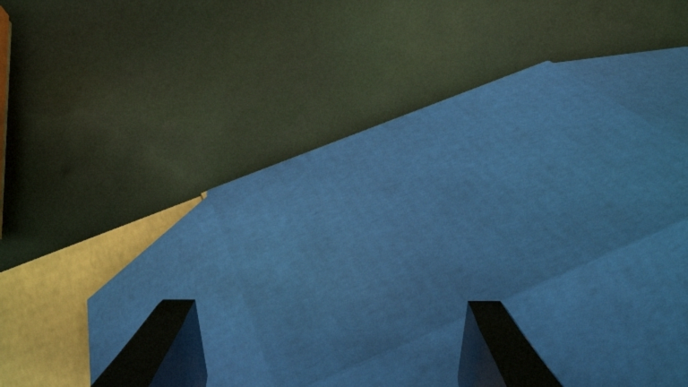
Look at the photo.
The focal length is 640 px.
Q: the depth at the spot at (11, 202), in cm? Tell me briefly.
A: Roughly 29.2 cm.
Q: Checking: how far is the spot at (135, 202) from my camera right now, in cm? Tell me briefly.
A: I'd say 29.2 cm.
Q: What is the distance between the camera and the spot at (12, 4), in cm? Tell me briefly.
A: The camera is 33.0 cm from the spot at (12, 4).
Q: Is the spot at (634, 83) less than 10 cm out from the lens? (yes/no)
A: no
